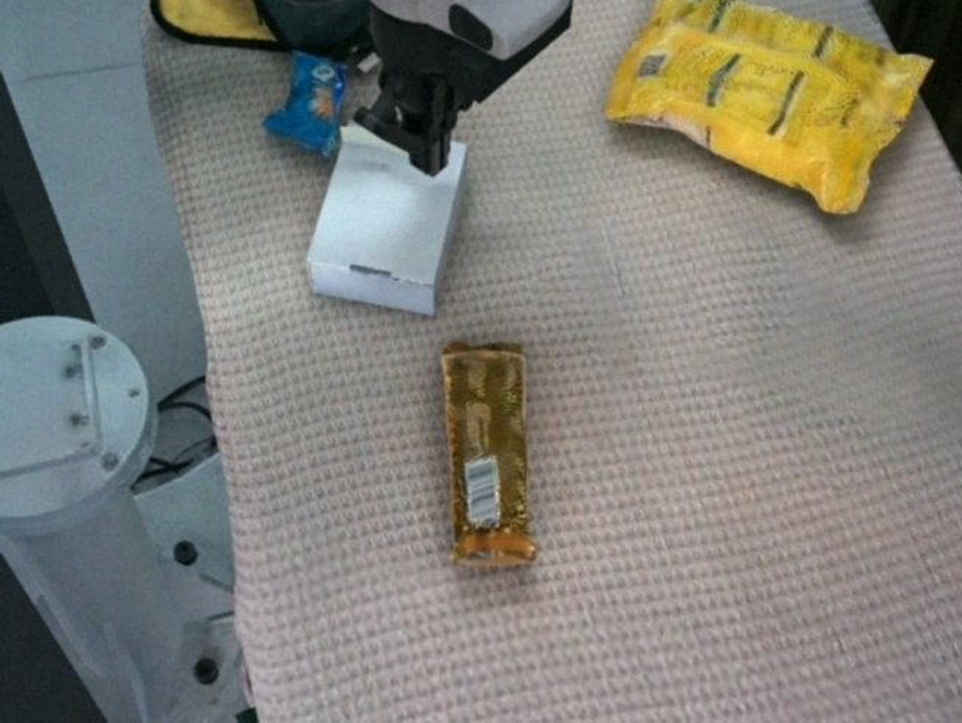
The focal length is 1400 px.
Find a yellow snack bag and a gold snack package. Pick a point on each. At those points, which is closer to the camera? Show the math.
Yellow snack bag: pixel (820, 120), depth: about 106.2 cm
Gold snack package: pixel (494, 435), depth: about 89.7 cm
Compare the depths: 89.7 < 106.2
Closer to the camera: gold snack package
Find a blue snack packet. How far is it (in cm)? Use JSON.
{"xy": [302, 112], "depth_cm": 107.1}
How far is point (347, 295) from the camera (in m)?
1.004
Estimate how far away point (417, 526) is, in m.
0.912
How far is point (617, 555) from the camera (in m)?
0.908
